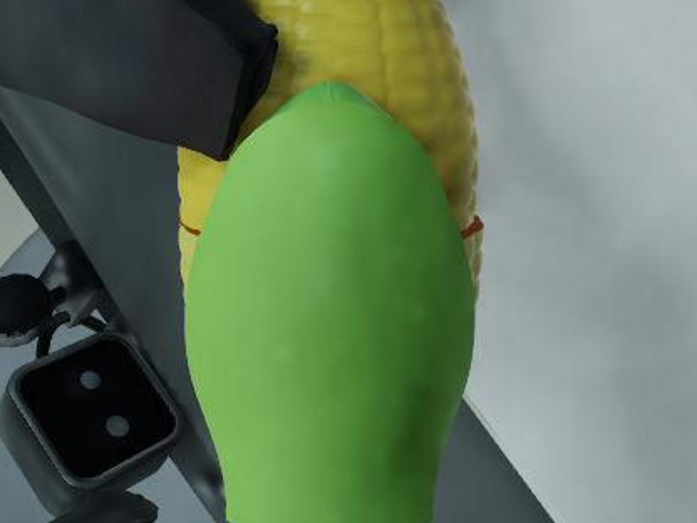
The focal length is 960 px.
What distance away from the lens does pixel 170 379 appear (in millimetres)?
316

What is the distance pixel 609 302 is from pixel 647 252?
0.015 m

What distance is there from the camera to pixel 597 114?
212mm

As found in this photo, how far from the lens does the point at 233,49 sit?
0.319 ft

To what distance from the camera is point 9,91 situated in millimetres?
330

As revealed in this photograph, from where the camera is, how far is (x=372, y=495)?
0.115m

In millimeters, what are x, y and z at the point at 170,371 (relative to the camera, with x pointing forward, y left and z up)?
(315, 59, -36)

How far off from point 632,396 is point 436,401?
4.85 inches

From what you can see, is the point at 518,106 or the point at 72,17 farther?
the point at 518,106

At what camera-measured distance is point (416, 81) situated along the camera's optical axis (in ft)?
0.352

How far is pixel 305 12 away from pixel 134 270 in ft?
0.725

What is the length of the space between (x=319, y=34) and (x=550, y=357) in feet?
0.475

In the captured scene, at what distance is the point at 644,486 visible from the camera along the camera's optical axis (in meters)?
0.226

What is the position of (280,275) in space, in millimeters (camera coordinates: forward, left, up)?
(103, 7, -2)

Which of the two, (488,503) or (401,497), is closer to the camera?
(401,497)

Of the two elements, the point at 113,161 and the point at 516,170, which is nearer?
the point at 516,170

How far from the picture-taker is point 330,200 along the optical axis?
0.334 ft
